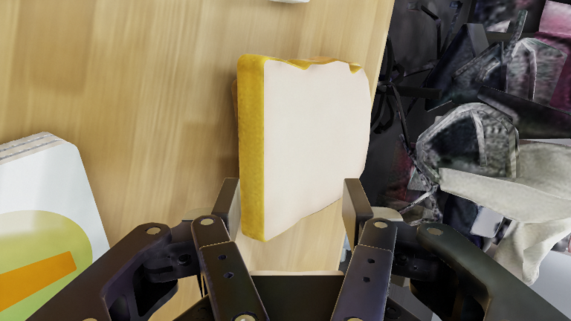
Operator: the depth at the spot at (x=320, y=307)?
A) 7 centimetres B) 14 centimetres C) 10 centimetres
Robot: C) 10 centimetres
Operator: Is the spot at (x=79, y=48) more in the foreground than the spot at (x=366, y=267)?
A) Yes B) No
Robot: B) No
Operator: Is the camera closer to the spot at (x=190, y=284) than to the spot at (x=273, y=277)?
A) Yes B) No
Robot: B) No
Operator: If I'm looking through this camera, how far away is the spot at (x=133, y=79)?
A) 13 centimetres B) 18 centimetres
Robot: B) 18 centimetres
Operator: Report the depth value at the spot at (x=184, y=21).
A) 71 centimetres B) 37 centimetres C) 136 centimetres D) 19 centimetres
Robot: D) 19 centimetres
